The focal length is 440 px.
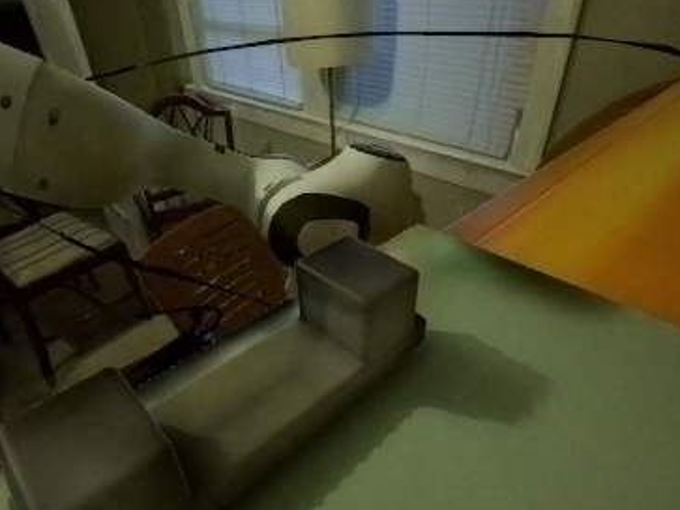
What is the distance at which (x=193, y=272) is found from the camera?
114.9cm

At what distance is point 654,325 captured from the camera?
7.48 inches

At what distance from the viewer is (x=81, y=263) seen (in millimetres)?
1696

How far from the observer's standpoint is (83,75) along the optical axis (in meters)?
1.867

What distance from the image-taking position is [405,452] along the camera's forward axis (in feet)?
0.454

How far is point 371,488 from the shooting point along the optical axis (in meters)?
0.128

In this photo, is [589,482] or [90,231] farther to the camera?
[90,231]

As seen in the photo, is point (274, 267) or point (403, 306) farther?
point (274, 267)

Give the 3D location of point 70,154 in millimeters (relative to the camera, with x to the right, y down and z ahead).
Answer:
(-207, -76, 336)

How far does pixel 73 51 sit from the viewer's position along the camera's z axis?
1.829 metres

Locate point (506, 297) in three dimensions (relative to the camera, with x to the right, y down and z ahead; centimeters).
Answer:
(7.9, 2.1, 20.8)

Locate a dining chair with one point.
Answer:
[14, 272]

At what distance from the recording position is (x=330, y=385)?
0.142 metres

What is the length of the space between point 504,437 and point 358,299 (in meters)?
0.068

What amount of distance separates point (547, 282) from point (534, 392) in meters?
0.076

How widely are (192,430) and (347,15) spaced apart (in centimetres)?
143.2

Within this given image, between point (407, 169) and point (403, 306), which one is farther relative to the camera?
point (407, 169)

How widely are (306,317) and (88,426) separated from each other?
0.083 meters
